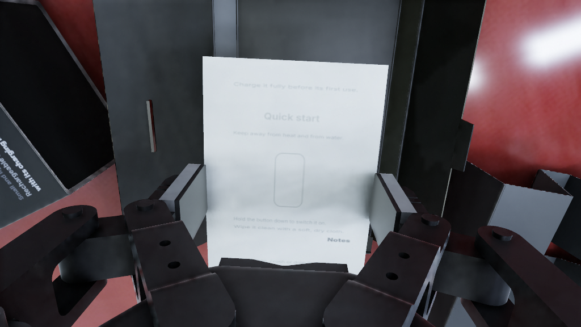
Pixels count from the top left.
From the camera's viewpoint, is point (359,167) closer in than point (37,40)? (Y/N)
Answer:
Y
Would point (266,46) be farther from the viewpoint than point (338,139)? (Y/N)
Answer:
Y
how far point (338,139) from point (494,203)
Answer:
About 10.6 centimeters apart.
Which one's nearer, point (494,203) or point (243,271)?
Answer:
Point (243,271).
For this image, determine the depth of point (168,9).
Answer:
The depth is 18.5 centimeters.
